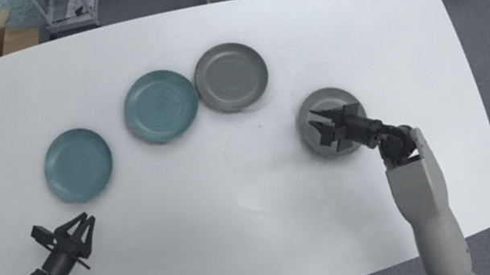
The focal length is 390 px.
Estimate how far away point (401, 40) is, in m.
1.049
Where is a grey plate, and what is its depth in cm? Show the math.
Pixel: (243, 73)
Edge pixels: (195, 76), (268, 76)
Size in pixels = 268 − 195 = 73 px
Real size ≈ 18.1 cm
Distance from the camera = focal length × real size ÷ size in pixels = 390 × 18.1 ÷ 73 = 96.7 cm
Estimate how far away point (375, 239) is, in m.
0.928
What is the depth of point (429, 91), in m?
1.026
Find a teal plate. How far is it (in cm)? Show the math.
Pixel: (161, 93)
Edge pixels: (124, 106), (198, 106)
Size in pixels = 198 − 124 = 74 px
Real size ≈ 18.5 cm
Distance from the camera = focal length × real size ÷ size in pixels = 390 × 18.5 ÷ 74 = 97.5 cm
